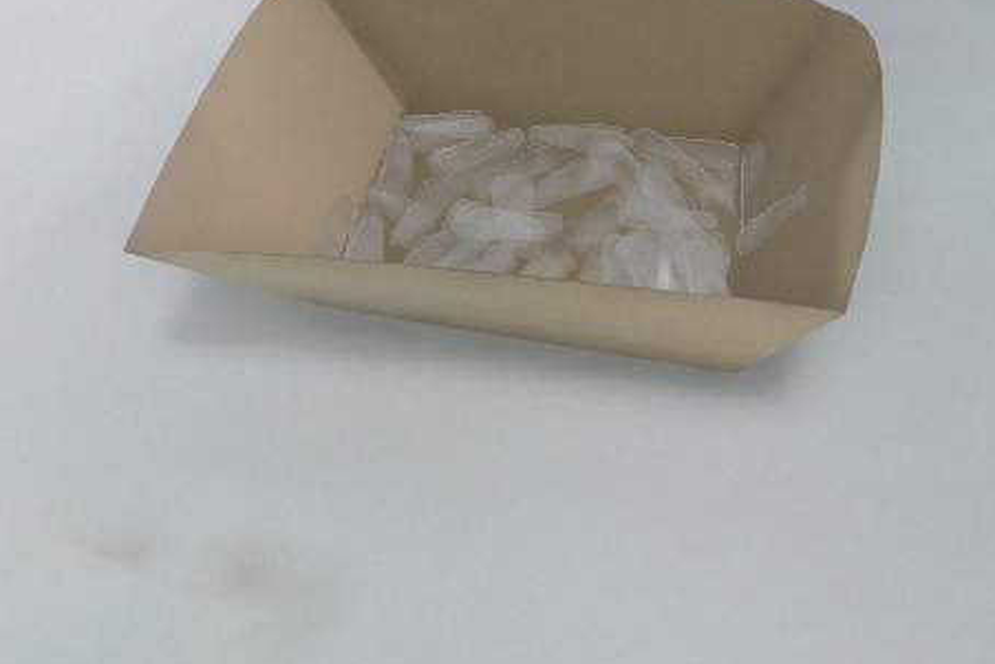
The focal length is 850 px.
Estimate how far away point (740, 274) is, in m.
0.24
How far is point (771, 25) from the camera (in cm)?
25.8
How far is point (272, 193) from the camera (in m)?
0.24
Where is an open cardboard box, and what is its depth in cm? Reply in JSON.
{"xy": [426, 23], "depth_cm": 28.1}
